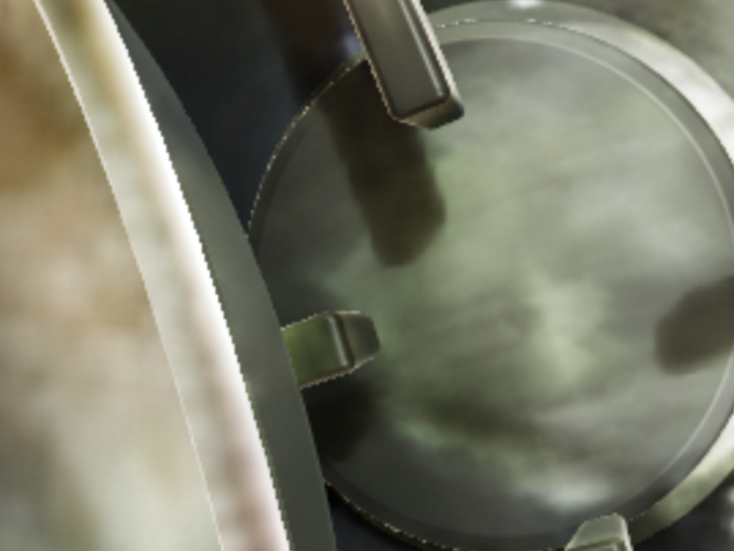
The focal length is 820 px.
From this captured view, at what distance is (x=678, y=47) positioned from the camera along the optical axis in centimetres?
13.0

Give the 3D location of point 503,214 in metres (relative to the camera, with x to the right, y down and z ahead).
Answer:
(0.021, -0.009, 0.125)

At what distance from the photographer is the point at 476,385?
0.127 m

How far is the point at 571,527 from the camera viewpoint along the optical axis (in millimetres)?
123

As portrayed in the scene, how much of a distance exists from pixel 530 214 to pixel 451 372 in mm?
28

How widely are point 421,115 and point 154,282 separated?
0.058 m

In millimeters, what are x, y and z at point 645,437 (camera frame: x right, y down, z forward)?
(42, 24, 118)

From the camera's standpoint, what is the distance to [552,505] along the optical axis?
0.123 m

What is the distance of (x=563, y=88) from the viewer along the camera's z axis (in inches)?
4.79

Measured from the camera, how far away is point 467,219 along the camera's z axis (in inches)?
5.01

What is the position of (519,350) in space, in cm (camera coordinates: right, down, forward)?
(2.4, 1.1, 12.4)

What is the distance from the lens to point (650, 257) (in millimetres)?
117

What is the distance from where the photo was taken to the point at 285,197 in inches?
5.48

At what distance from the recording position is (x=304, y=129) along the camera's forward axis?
138 mm
